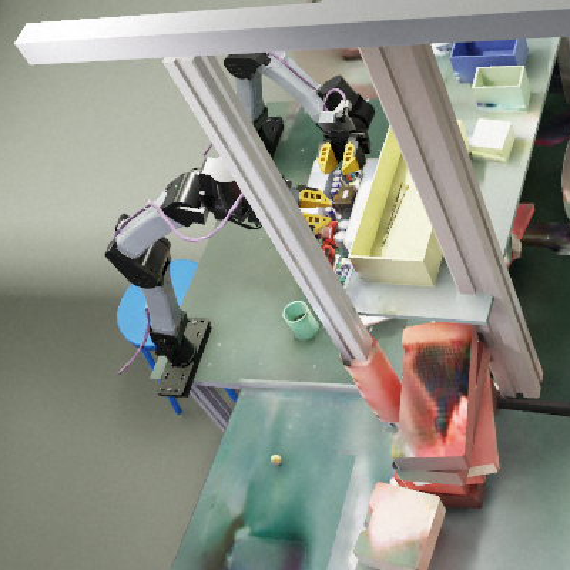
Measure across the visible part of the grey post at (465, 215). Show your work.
Real span ≈ 8.8 cm
Opposite edges: (433, 228), (485, 207)
Span in pixels = √((485 − 433)² + (228 − 207)²) = 56 px
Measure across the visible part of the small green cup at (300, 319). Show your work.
Real span ≈ 8.6 cm
Opposite edges: (290, 303), (312, 336)
Span in pixels = √((312 − 290)² + (336 − 303)²) = 40 px
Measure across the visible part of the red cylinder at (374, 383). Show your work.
Real span ≈ 7.7 cm
Opposite edges: (360, 392), (394, 371)
Span in pixels = √((394 − 360)² + (392 − 371)²) = 40 px
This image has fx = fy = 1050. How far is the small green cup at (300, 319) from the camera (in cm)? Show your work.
Distance from the camera = focal length × real span ÷ span in pixels = 1050 × 8.6 ÷ 40 = 225.8 cm
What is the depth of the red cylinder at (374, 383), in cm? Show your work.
Distance from the camera = focal length × real span ÷ span in pixels = 1050 × 7.7 ÷ 40 = 202.1 cm
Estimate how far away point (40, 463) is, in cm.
329.2
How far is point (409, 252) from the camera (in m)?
1.862
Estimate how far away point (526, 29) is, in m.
1.132
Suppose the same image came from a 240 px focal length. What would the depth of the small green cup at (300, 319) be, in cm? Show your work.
Distance from the camera = focal length × real span ÷ span in pixels = 240 × 8.6 ÷ 40 = 51.6 cm
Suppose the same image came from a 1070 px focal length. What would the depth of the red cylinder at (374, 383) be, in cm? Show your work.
Distance from the camera = focal length × real span ÷ span in pixels = 1070 × 7.7 ÷ 40 = 206.0 cm
